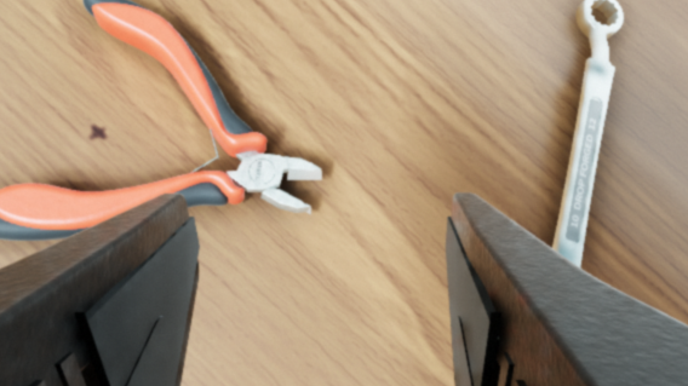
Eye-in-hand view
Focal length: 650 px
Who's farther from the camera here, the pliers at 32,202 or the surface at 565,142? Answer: the surface at 565,142
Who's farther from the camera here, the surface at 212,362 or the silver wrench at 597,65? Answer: the silver wrench at 597,65
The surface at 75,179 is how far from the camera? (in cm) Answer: approximately 23.0 cm
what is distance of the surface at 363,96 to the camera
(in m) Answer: approximately 0.254 m
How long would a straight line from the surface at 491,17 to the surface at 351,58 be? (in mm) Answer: approximately 64 mm
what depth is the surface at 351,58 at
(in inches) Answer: approximately 10.1 in
